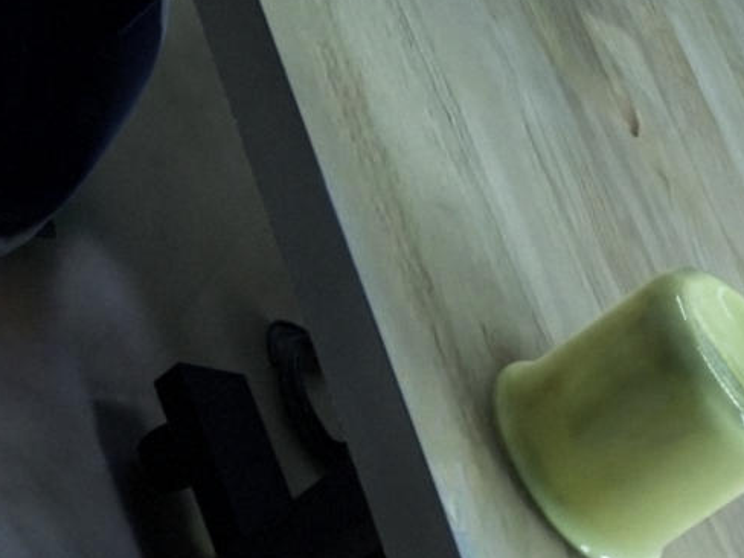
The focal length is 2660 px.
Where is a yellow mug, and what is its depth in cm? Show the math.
Location: (682, 342)
Edge pixels: (589, 323), (714, 511)
Size in the image = sqrt((714 - 589)**2 + (511 - 323)**2) = 226 px
True size ~ 8.5 cm
Distance from the camera = focal length * true size / size in the image = 2660 * 8.5 / 226 = 100.0 cm
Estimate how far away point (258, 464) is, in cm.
196.0
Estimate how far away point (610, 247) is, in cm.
118.6
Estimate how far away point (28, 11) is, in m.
1.938
